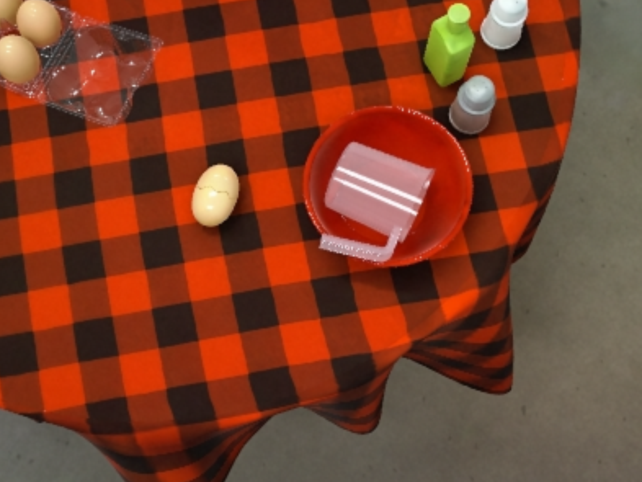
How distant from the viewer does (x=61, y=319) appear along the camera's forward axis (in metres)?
0.961

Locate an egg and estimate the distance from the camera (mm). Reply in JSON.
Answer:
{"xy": [13, 51], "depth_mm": 967}

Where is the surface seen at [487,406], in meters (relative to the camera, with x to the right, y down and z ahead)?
(0.284, 0.282, 1.683)

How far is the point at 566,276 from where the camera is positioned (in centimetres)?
174.4

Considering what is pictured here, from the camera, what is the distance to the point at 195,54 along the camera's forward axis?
1.039m

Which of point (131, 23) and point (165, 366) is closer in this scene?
point (165, 366)

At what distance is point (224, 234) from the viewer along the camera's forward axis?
986mm

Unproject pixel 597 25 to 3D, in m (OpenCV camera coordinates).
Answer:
(0.526, -0.412, 1.873)

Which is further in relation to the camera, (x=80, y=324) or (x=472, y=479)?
(x=472, y=479)

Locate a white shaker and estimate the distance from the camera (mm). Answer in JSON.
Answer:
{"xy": [502, 30], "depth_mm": 1008}

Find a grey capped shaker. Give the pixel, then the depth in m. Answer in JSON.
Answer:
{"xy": [471, 105], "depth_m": 0.963}

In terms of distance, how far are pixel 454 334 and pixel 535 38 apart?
32.7 centimetres

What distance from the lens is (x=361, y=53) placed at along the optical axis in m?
1.041

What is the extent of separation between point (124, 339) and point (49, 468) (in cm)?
79.8

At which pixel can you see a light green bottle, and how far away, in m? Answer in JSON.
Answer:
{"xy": [453, 59], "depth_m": 0.967}

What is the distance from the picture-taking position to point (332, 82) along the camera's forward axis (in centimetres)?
103.1

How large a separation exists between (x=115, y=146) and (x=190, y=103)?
0.091 m

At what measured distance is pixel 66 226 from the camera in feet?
3.238

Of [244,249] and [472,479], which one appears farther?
[472,479]

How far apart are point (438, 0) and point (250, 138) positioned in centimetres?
25.6

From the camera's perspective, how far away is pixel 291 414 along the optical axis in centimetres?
167.7
